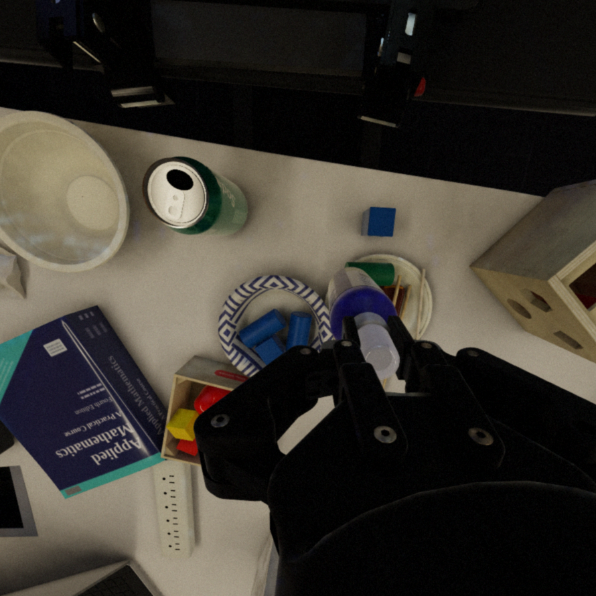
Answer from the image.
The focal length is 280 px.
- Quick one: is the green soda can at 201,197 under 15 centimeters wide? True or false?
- true
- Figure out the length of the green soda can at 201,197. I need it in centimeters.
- 11.2 centimeters
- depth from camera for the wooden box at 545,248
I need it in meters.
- 0.280 meters
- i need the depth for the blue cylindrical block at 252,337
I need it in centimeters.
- 37.1 centimeters
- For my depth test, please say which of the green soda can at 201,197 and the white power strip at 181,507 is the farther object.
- the white power strip
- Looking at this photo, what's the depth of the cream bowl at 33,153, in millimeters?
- 311 millimeters
